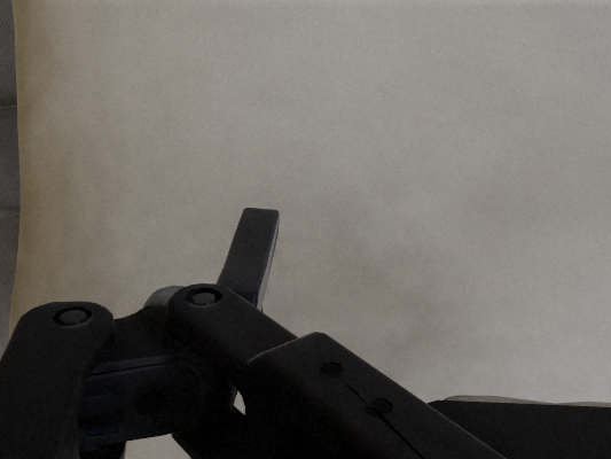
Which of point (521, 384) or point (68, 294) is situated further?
point (68, 294)

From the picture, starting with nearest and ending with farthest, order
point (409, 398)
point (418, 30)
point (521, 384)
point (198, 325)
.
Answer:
point (409, 398) → point (198, 325) → point (521, 384) → point (418, 30)

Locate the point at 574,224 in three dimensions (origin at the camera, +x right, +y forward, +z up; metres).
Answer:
(0.077, 0.213, 0.001)

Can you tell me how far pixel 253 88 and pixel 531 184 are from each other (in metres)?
0.09

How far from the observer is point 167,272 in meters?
0.22

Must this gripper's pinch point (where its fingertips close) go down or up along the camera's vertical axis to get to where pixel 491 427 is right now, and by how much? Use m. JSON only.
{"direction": "down", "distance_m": 0.024}

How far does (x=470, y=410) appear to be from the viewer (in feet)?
0.32

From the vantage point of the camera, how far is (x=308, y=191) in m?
0.22

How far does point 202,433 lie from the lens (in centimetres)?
12.0

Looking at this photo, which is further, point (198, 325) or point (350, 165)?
point (350, 165)

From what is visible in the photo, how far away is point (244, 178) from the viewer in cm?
22.3

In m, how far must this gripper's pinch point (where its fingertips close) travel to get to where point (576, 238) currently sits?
0.06

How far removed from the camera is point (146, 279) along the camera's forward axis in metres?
0.22

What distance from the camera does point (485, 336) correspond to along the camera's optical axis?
20.7cm

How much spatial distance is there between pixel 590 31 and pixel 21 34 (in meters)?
0.19

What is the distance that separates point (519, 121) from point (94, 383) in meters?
0.16

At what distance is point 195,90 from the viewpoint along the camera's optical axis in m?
0.23

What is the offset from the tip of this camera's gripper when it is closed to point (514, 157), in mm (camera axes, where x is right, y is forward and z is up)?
(26, 48, 22)

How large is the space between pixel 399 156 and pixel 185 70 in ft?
0.24

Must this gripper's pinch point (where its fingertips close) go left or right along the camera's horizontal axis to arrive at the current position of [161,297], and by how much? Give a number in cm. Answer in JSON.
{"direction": "left", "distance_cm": 6.1}

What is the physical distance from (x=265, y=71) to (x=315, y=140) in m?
0.03

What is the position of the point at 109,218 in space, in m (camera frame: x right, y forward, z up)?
(-0.060, 0.228, 0.003)

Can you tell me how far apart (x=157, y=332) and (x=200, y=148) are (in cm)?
11.6

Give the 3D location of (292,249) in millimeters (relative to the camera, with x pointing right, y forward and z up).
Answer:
(-4, 216, -6)

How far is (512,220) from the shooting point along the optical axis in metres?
0.21

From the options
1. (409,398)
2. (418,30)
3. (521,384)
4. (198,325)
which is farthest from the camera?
(418,30)

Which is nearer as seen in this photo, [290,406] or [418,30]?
[290,406]
